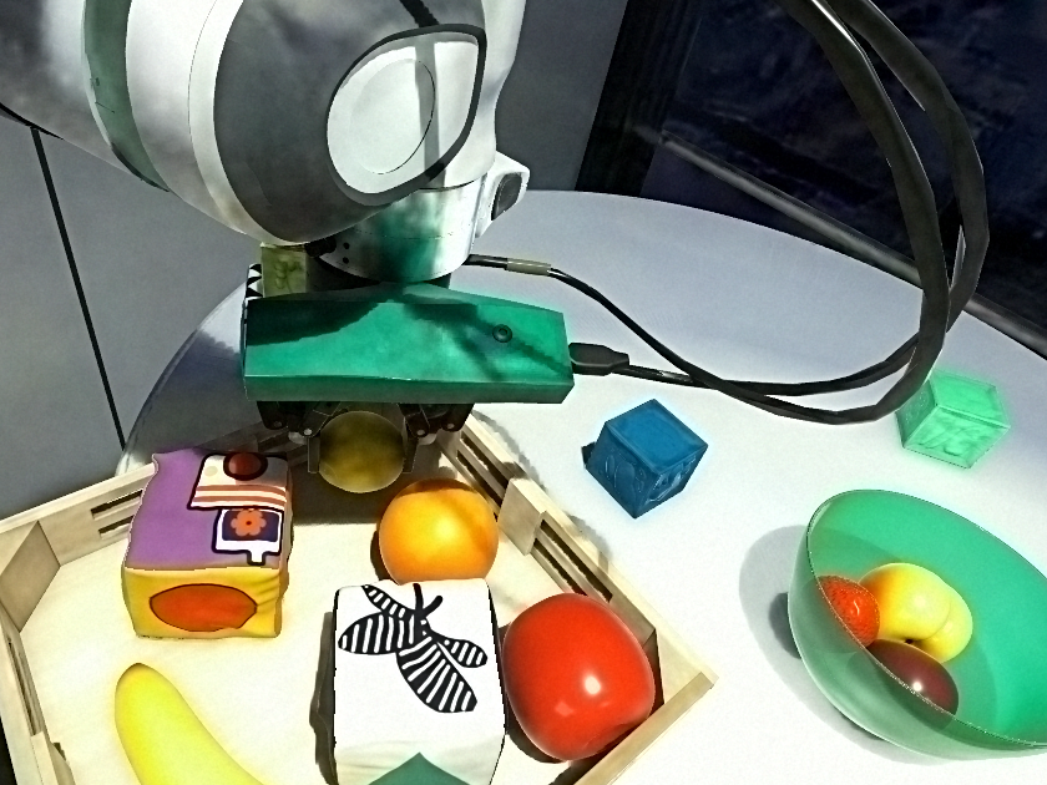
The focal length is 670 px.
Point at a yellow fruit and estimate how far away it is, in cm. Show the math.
Position in the image: (360, 449)
Opposite edges: (361, 411), (361, 491)
Span in pixels = 491 - 411 = 80 px
Actual span ≈ 5.2 cm
Distance from the camera = focal length · actual span / span in pixels = 670 · 5.2 / 80 = 43.5 cm
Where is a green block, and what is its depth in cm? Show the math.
Position in the image: (937, 413)
Opposite edges: (940, 459), (967, 377)
Span in pixels = √((967 - 940)² + (459 - 377)²) = 86 px
Actual span ≈ 7.5 cm
Distance from the camera = focal length · actual span / span in pixels = 670 · 7.5 / 86 = 58.4 cm
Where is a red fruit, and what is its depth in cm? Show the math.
Position in the image: (572, 710)
Opposite edges: (511, 706), (638, 642)
Span in pixels = √((638 - 511)² + (706 - 642)²) = 142 px
Actual span ≈ 7.2 cm
Distance from the camera = focal length · actual span / span in pixels = 670 · 7.2 / 142 = 34.0 cm
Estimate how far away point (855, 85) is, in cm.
12.4
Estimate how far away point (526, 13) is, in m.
1.088
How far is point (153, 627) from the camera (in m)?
0.367
